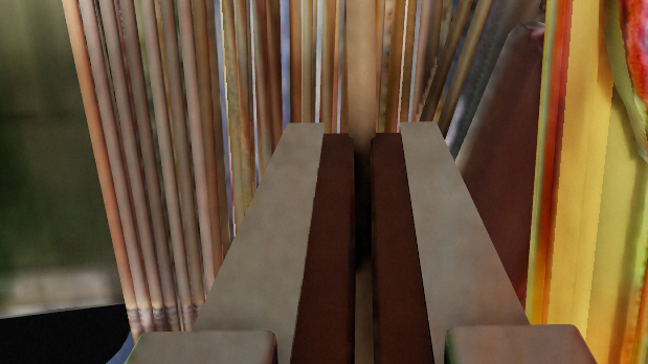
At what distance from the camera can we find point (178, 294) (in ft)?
0.713

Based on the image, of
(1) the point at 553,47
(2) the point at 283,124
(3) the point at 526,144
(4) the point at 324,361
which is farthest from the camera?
(2) the point at 283,124

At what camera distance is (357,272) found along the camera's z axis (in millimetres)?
85

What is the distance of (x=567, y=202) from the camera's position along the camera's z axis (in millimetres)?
146

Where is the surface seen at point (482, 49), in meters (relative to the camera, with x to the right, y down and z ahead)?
(0.038, -0.032, 0.193)

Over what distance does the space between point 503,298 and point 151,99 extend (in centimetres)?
16.1

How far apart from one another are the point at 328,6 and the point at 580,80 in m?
0.066

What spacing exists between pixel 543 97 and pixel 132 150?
4.27 inches

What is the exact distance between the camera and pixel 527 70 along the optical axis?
6.69 inches

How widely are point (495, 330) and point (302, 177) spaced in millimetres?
35

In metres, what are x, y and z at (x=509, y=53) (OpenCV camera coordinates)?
(0.040, -0.028, 0.175)

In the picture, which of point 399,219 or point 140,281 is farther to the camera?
point 140,281

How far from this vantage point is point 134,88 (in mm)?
194

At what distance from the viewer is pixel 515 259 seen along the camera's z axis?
0.185 meters

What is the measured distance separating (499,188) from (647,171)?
32 mm

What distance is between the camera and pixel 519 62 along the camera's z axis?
17.0 cm

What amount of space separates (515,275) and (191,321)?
0.280ft

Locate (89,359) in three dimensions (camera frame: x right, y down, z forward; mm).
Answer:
(-208, 158, 753)

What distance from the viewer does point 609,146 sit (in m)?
0.171

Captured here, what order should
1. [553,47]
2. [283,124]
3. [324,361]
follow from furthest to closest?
[283,124] > [553,47] > [324,361]

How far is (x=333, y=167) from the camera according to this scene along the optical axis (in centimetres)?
7.2

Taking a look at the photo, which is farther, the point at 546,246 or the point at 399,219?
the point at 546,246

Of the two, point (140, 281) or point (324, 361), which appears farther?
point (140, 281)
